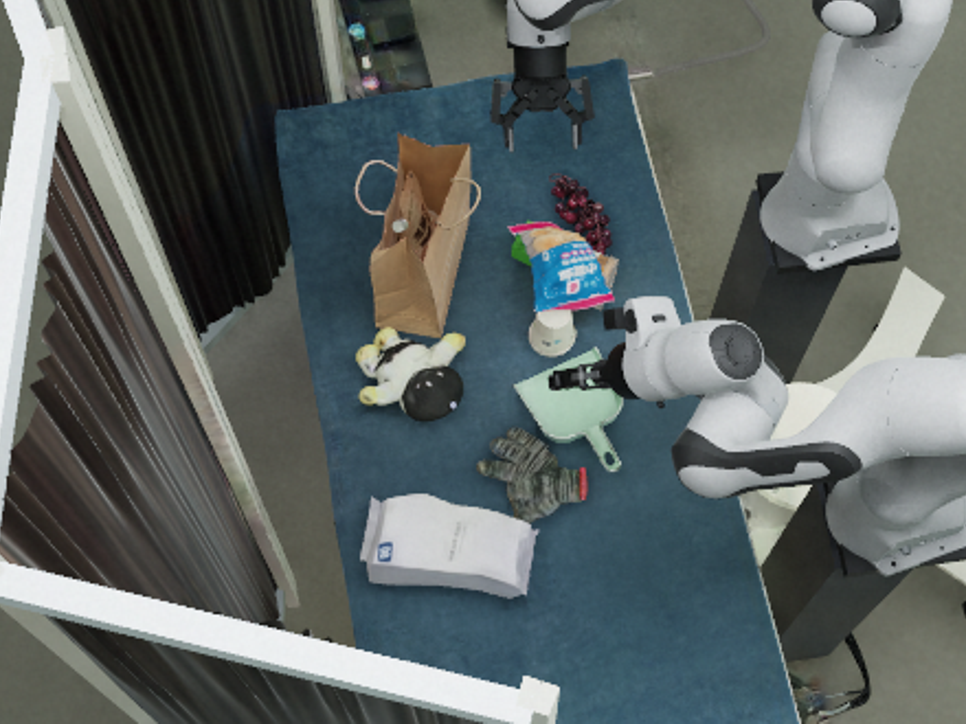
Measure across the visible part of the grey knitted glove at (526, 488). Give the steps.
Physical size ≈ 10.3 cm
Opposite edges: (513, 508), (550, 452)
Size in the image = √((550 - 513)² + (508 - 452)²) = 67 px
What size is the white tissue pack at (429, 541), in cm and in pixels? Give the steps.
Physical size ≈ 24.0 cm
Opposite edges: (364, 534), (532, 553)
Size in the image = √((532 - 364)² + (553 - 534)²) = 169 px
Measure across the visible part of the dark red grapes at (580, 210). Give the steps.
Physical size ≈ 12.7 cm
Opposite edges: (555, 186), (612, 239)
Size in the image = √((612 - 555)² + (239 - 186)²) = 78 px
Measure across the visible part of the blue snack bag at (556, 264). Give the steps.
Physical size ≈ 9.7 cm
Opposite edges: (531, 273), (592, 252)
Size in the image = √((592 - 531)² + (273 - 252)²) = 65 px
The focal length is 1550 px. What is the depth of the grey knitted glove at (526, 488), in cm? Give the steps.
Depth = focal length × physical size / size in the image = 1550 × 10.3 / 67 = 238.3 cm
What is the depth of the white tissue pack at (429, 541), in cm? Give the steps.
Depth = focal length × physical size / size in the image = 1550 × 24.0 / 169 = 220.1 cm
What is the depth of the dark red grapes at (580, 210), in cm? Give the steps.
Depth = focal length × physical size / size in the image = 1550 × 12.7 / 78 = 252.4 cm
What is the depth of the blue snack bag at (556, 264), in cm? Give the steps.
Depth = focal length × physical size / size in the image = 1550 × 9.7 / 65 = 231.3 cm
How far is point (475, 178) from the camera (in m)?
2.491
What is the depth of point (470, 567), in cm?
213.2
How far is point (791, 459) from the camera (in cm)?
175.2
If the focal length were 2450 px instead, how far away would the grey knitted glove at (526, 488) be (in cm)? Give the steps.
Depth = focal length × physical size / size in the image = 2450 × 10.3 / 67 = 376.6 cm
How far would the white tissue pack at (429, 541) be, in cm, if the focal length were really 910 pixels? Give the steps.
Depth = focal length × physical size / size in the image = 910 × 24.0 / 169 = 129.2 cm
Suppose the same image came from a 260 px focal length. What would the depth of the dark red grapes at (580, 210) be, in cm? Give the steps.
Depth = focal length × physical size / size in the image = 260 × 12.7 / 78 = 42.3 cm
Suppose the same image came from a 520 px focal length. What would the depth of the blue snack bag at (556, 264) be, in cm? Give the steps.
Depth = focal length × physical size / size in the image = 520 × 9.7 / 65 = 77.6 cm
